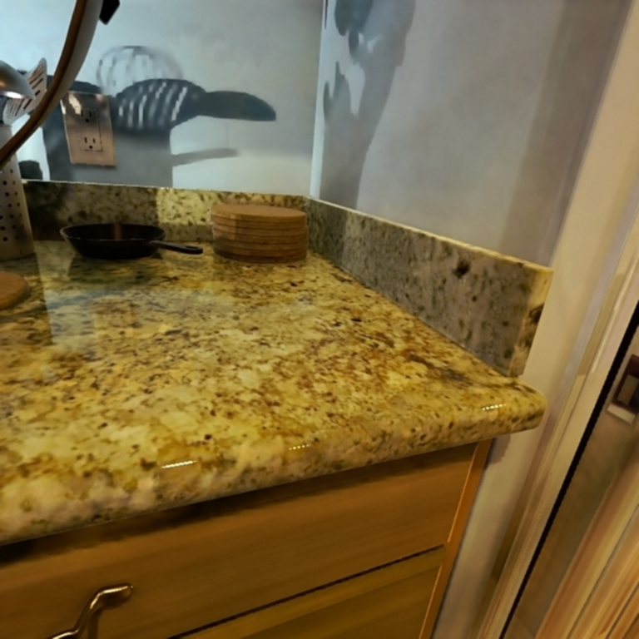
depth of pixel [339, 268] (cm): 66.7
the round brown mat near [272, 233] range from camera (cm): 63.4
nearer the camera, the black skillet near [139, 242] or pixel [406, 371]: pixel [406, 371]
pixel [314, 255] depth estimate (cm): 75.3
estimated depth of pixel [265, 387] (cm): 29.2
